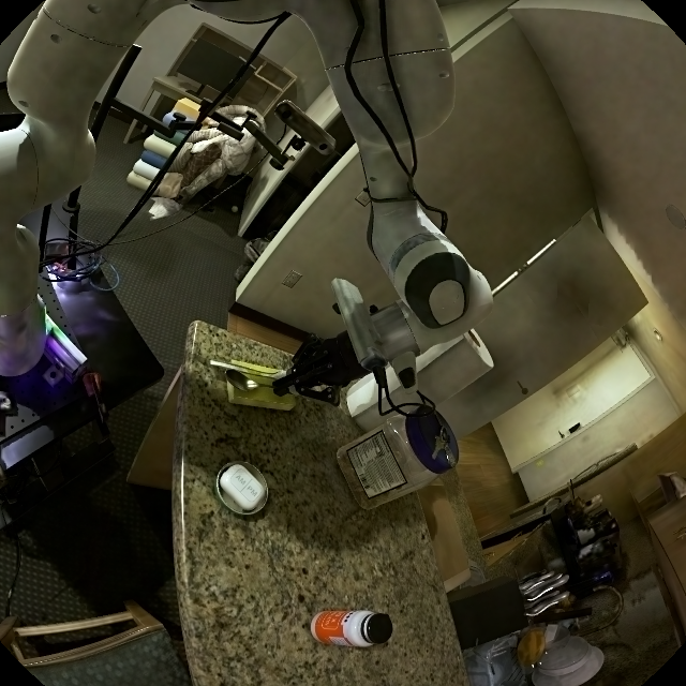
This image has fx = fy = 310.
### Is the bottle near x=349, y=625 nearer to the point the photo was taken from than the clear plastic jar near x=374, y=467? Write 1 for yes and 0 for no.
1

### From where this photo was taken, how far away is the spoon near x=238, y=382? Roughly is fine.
The z-distance from the camera to the spoon near x=238, y=382 is 45 cm.

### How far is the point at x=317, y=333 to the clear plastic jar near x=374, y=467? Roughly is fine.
A straight line from the point at x=317, y=333 to the clear plastic jar near x=374, y=467 would be 190 cm long.

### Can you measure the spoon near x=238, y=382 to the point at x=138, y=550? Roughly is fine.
A straight line from the spoon near x=238, y=382 to the point at x=138, y=550 would be 101 cm long.

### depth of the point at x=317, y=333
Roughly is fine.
By my estimate, the point at x=317, y=333 is 234 cm from the camera.

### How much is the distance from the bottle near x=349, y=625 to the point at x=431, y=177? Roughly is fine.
Measured in 3D, the distance from the bottle near x=349, y=625 to the point at x=431, y=177 is 185 cm.

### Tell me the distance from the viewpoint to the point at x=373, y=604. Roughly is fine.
The depth of the point at x=373, y=604 is 37 cm.

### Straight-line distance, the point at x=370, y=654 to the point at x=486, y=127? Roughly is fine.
The point at x=370, y=654 and the point at x=486, y=127 are 207 cm apart.

